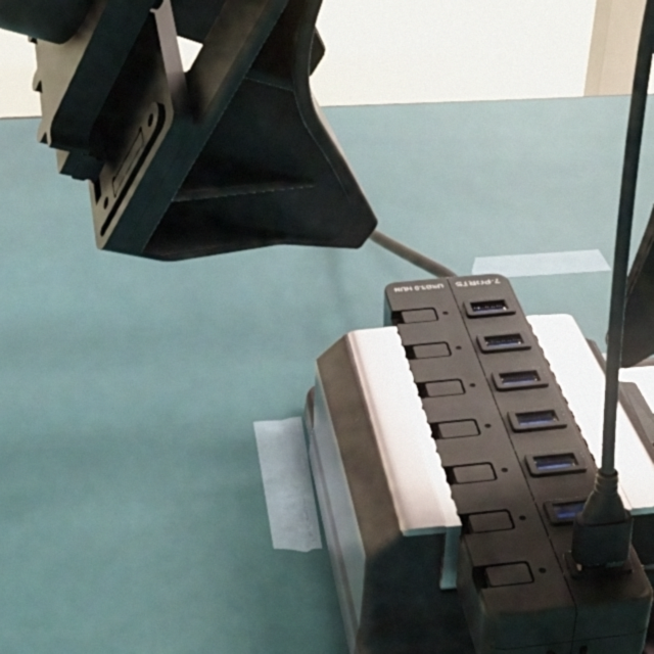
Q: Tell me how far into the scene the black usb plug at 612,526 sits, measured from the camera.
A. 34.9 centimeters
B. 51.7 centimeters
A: A
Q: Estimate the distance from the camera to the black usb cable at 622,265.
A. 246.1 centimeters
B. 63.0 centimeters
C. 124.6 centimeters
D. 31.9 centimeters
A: D
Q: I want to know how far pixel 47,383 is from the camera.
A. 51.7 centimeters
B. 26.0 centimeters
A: A
